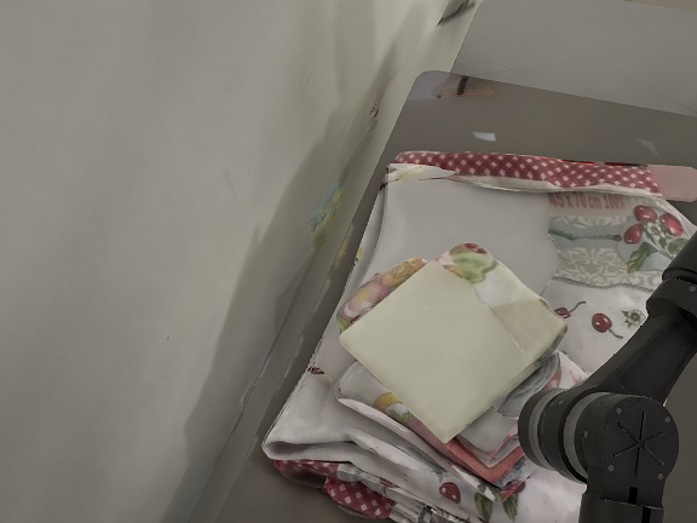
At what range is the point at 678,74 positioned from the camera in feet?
4.049

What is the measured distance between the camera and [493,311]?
891mm

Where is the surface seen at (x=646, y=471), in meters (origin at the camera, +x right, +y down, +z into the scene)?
(0.177, 0.124, 0.615)

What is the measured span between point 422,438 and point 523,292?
15.5 centimetres

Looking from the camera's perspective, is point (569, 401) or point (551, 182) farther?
point (551, 182)

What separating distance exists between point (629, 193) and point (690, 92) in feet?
0.736

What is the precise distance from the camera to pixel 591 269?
1017mm

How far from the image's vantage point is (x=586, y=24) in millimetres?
1299

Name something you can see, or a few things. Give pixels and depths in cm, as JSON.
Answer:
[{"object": "folded cream towel", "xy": [455, 354], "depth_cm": 86.8}]

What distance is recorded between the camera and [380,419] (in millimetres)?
911

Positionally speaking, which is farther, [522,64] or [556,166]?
[522,64]

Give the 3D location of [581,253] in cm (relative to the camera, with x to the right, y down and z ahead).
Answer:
(23.2, -0.8, 103.1)

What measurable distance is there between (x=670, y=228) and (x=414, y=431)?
1.151ft

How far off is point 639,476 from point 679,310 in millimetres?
119

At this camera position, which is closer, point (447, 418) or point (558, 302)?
point (447, 418)

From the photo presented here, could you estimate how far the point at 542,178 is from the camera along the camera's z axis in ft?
3.558

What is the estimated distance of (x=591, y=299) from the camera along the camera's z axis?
3.262ft

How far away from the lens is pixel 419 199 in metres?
1.088
